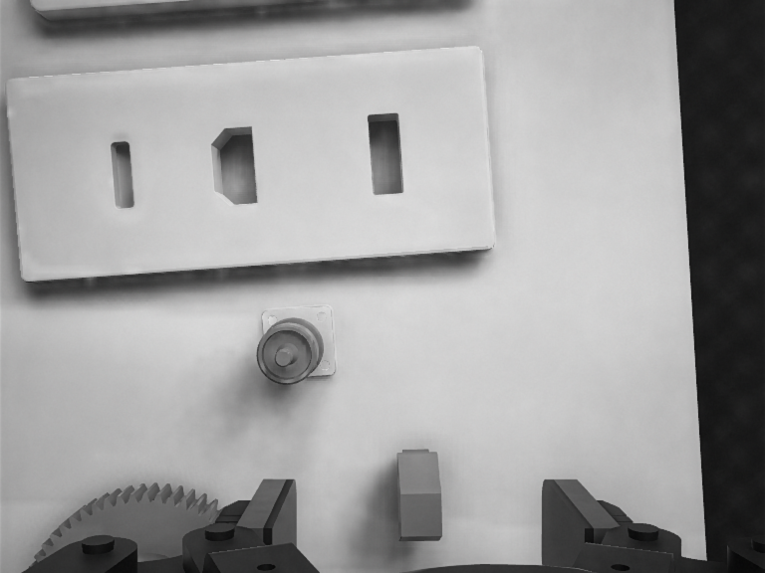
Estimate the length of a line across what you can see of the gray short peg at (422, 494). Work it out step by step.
True size ≈ 1.0 cm
Opposite edges: (397, 495), (441, 494)
Size in the image = sqrt((441 - 397)^2 + (495 - 494)^2) = 44 px
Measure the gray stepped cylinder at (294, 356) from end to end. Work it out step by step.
True size ≈ 1.4 cm
Opposite edges: (268, 329), (311, 373)
Size in the image = sqrt((311 - 268)^2 + (373 - 329)^2) = 62 px
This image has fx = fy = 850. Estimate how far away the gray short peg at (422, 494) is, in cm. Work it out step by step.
Depth = focal length * true size / size in the image = 850 * 1.0 / 44 = 19.3 cm
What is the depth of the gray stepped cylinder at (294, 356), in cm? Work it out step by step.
Depth = focal length * true size / size in the image = 850 * 1.4 / 62 = 19.2 cm
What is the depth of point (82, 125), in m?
0.207
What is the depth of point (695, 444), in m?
0.219
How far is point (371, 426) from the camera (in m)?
0.218
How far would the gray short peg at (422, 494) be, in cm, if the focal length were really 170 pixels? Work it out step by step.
Depth = focal length * true size / size in the image = 170 * 1.0 / 44 = 3.9 cm
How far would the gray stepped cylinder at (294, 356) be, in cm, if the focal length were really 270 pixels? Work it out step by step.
Depth = focal length * true size / size in the image = 270 * 1.4 / 62 = 6.1 cm
